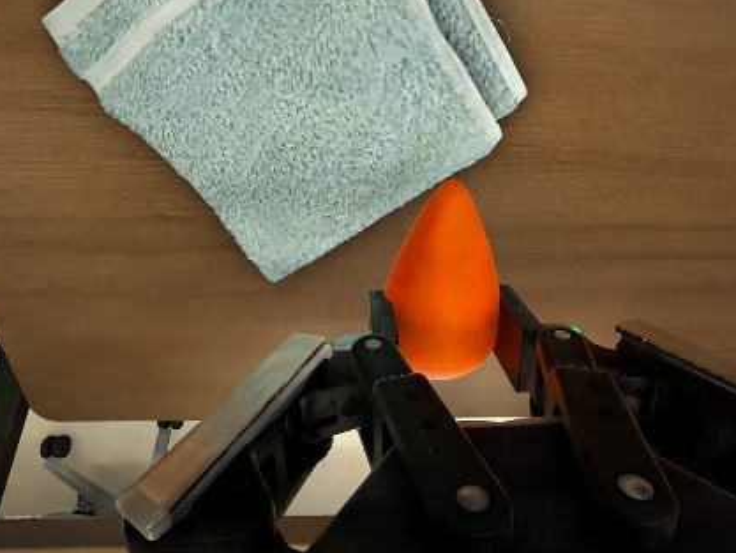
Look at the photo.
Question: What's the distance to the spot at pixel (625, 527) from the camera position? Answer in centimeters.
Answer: 6.8

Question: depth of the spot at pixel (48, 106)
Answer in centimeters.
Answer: 25.2

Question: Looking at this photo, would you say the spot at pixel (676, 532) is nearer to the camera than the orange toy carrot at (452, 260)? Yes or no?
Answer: Yes.

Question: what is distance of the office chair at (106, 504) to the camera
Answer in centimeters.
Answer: 128.0

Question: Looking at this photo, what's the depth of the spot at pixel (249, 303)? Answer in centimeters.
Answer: 31.5

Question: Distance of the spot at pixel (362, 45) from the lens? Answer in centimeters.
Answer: 22.2

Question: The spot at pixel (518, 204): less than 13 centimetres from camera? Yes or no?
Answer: No.

